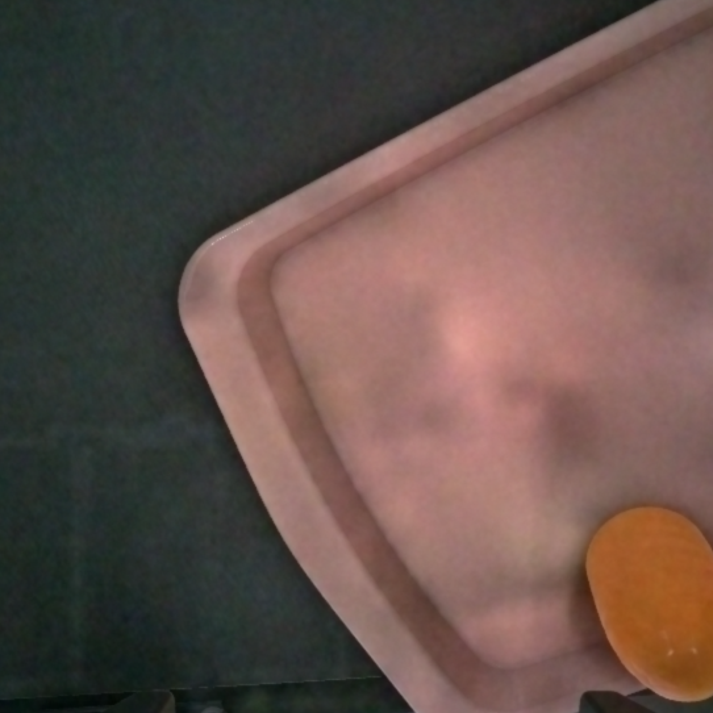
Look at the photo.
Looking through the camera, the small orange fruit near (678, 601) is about 21.7 cm away.
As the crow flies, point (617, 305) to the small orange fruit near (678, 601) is 6.7 cm.
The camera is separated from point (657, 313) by 22.2 cm.
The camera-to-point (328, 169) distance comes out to 21.8 cm.
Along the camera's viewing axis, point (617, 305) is 22.2 cm out.
